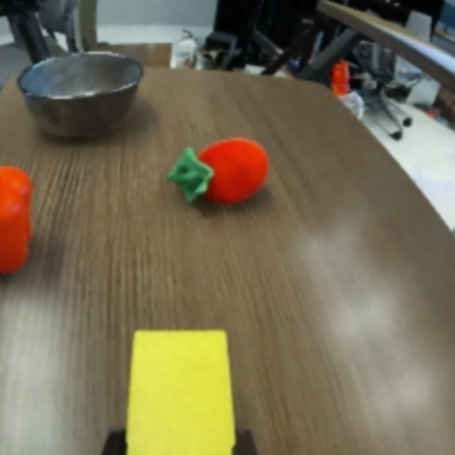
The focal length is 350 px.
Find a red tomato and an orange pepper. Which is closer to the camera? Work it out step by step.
Red tomato: pixel (224, 176), depth: about 22.5 cm
Orange pepper: pixel (6, 205), depth: about 15.5 cm
Depths: 15.5 < 22.5
Closer: orange pepper
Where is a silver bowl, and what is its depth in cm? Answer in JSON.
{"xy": [85, 85], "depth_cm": 34.7}
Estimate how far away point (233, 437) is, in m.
0.083
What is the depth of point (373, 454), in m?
0.136
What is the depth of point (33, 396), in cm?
14.4
